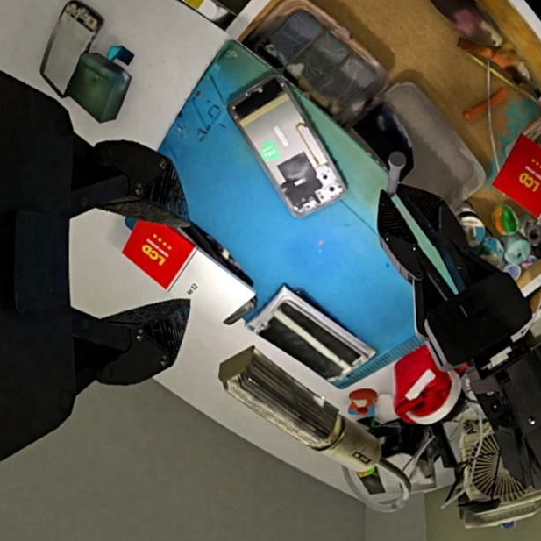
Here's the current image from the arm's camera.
From the camera, how far is the point at column 452, row 334 in m?
roughly 0.209 m
Measured from the camera, is the flat rectangular slab near column 260, row 314 farther than the grey screwdriver near column 396, row 164? Yes or no?
yes
Give me the range from the camera to the open silver smartphone near column 274, row 127. Report lengths in m.
roughly 0.334 m
Which sits in front relative to the camera, the point at column 422, row 454 or the dark green box near column 96, row 92?
the dark green box near column 96, row 92
